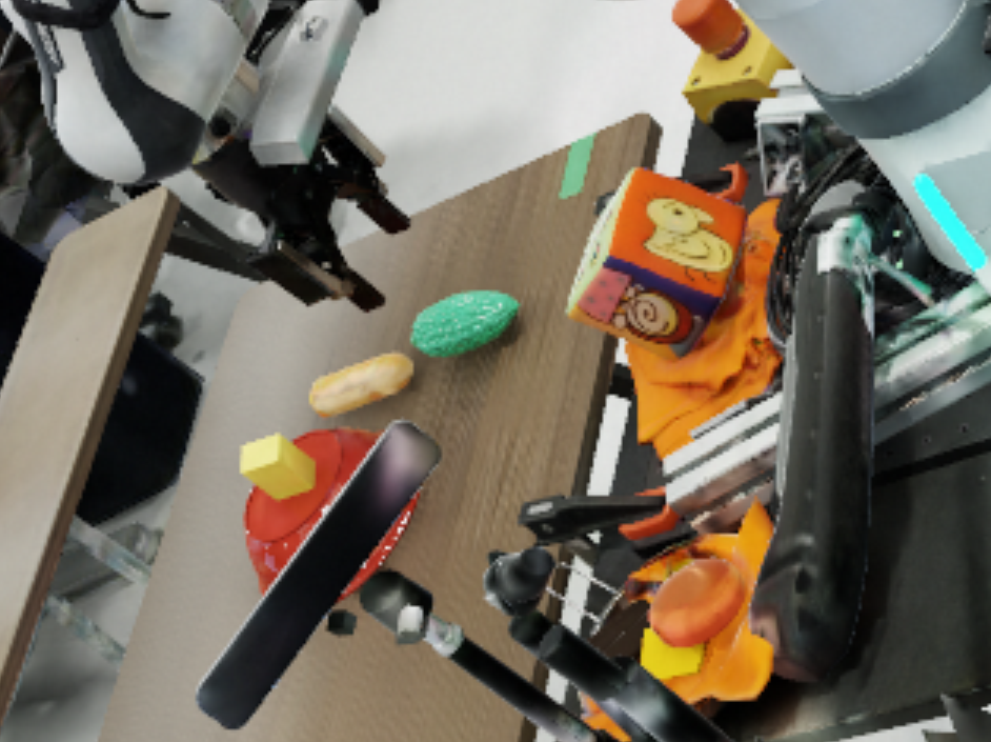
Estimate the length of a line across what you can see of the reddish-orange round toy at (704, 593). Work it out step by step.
Actual size: about 5.9 cm
Edge pixels: (659, 639), (733, 565)
Apparent size = sqrt((733 - 659)^2 + (639 - 565)^2) = 105 px
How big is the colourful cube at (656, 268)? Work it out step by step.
Actual size: about 10.4 cm
Edge pixels: (627, 340), (691, 186)
Apparent size = sqrt((691 - 627)^2 + (340 - 186)^2) = 167 px
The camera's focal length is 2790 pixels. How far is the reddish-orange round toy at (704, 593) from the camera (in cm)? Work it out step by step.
Distance = focal length * actual size / apparent size = 2790 * 5.9 / 105 = 156.8 cm
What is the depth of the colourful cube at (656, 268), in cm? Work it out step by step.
Distance = focal length * actual size / apparent size = 2790 * 10.4 / 167 = 173.7 cm
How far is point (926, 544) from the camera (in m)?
1.548
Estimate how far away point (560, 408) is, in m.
1.935
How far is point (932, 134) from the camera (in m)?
1.496
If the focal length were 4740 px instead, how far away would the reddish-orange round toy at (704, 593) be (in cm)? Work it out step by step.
Distance = focal length * actual size / apparent size = 4740 * 5.9 / 105 = 266.3 cm
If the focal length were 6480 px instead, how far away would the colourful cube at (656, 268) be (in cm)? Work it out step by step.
Distance = focal length * actual size / apparent size = 6480 * 10.4 / 167 = 403.5 cm
